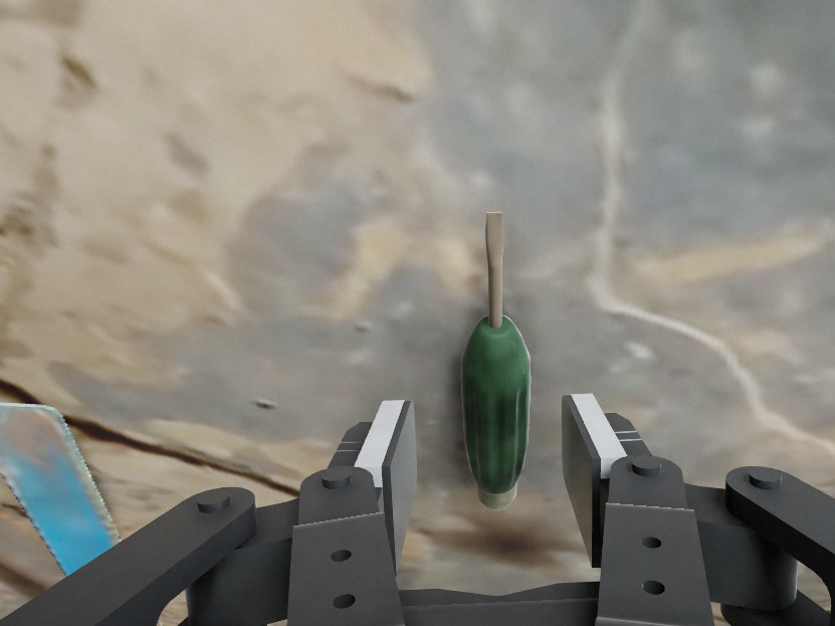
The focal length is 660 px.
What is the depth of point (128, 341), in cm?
15.5
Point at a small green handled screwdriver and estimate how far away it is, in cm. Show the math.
Pixel: (487, 351)
Edge pixels: (461, 361), (530, 361)
Apparent size = 530 − 461 = 69 px
Real size ≈ 1.5 cm
Distance from the camera = focal length × real size / apparent size = 660 × 1.5 / 69 = 14.3 cm
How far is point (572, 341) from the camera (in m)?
0.16
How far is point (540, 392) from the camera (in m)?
0.17
